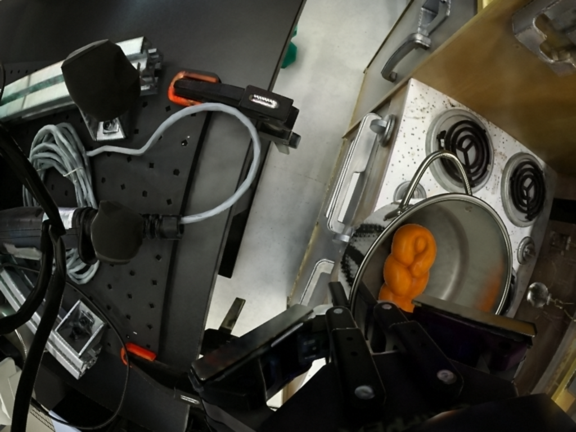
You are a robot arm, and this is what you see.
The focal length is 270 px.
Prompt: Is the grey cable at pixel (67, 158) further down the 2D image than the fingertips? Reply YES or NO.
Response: NO

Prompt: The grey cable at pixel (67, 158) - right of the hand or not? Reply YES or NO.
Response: NO

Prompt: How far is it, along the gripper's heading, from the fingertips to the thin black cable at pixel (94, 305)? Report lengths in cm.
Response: 3.7 centimetres

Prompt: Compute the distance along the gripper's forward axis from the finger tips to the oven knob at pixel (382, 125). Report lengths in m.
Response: 0.243 metres

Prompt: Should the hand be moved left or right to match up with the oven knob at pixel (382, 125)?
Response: Right

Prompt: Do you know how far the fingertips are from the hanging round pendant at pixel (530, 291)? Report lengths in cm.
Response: 41.2 centimetres

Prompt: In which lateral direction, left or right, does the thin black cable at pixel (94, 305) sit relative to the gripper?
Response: Left

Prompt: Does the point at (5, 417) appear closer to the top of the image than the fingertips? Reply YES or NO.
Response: NO

